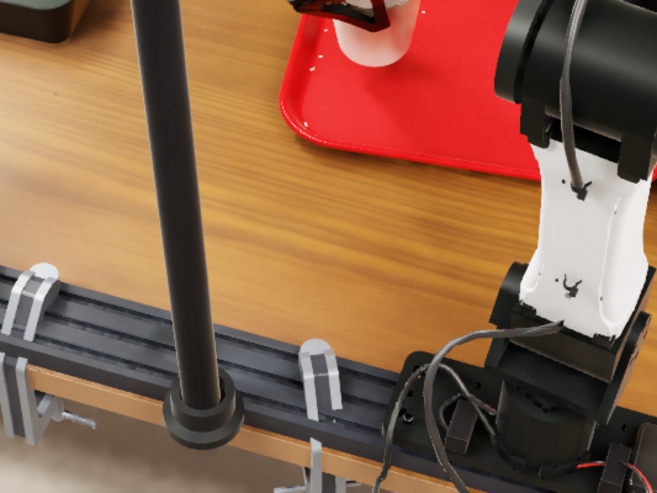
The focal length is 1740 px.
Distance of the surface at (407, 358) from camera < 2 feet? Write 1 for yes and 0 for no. 0
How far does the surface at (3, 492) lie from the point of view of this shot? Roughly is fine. 7 feet
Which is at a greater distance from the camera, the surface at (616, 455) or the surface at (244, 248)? The surface at (244, 248)
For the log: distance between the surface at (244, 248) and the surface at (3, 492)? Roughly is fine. 3 feet
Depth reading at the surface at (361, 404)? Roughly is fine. 4 feet
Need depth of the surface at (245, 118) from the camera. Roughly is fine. 4 feet
